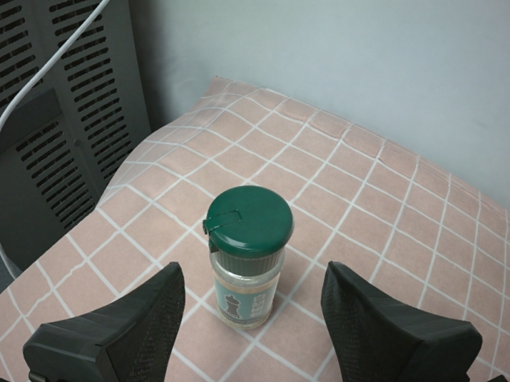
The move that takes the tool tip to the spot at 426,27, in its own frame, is 18.2cm to the right, 17.7cm up and 15.4cm forward.
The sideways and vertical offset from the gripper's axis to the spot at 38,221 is 32.5cm to the left and 6.9cm down.
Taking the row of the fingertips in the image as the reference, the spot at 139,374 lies below it.
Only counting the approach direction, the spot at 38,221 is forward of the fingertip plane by 22.6cm.
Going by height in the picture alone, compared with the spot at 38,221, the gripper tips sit lower.
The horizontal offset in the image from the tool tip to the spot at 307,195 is 5.4cm to the right.
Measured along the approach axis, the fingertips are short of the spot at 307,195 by 14.9cm.
